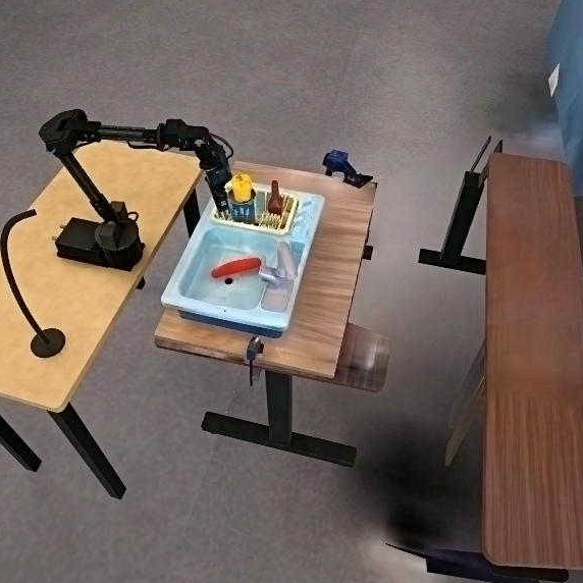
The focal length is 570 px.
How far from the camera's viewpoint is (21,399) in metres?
1.16

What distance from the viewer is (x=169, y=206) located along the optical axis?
1.49 meters

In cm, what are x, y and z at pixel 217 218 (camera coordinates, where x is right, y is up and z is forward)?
(-17.0, 16.8, 129.3)

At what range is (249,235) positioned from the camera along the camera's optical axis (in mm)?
1287

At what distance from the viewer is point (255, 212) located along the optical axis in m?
1.33

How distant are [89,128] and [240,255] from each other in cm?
42.9

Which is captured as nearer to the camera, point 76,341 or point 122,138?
point 122,138

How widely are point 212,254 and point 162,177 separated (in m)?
0.38

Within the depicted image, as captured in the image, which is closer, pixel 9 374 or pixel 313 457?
pixel 9 374

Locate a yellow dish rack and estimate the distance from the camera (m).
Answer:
(290, 201), 1.346 m

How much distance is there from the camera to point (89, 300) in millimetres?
1303

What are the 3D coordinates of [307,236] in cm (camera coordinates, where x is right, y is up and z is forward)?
(3.5, 12.3, 127.1)

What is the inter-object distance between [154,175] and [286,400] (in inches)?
28.01

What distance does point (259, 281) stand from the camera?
126.4 cm

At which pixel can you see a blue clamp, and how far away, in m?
(354, 179), 1.471 m

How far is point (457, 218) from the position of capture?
6.570 feet

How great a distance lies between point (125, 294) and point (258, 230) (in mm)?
342

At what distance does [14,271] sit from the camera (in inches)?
53.30

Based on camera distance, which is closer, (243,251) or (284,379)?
(243,251)
